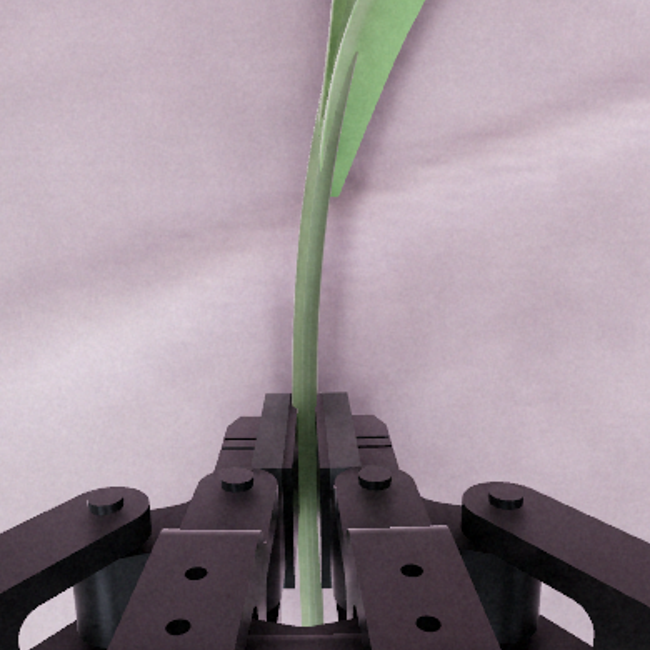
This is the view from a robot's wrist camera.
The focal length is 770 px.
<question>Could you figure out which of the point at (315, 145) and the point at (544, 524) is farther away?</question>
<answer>The point at (315, 145)</answer>
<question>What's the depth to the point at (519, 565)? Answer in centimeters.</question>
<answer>10.0 cm</answer>
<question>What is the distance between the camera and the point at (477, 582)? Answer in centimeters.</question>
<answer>10.7 cm</answer>
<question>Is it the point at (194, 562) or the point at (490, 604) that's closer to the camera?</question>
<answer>The point at (194, 562)</answer>
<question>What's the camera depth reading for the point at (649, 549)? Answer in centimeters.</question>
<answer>9.7 cm</answer>
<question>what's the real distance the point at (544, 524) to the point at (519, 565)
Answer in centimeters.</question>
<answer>0.7 cm</answer>
